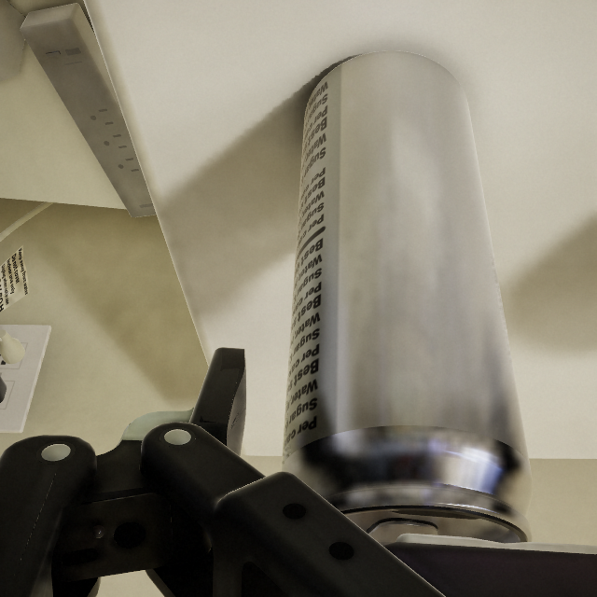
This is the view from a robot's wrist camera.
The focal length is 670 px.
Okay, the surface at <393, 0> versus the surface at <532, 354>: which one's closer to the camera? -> the surface at <393, 0>
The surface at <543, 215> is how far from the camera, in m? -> 0.28 m
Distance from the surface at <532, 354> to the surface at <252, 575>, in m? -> 0.29 m
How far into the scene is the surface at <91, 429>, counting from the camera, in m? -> 0.60 m
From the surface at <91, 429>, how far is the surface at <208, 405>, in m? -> 0.51 m
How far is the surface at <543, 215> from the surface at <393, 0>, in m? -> 0.12 m
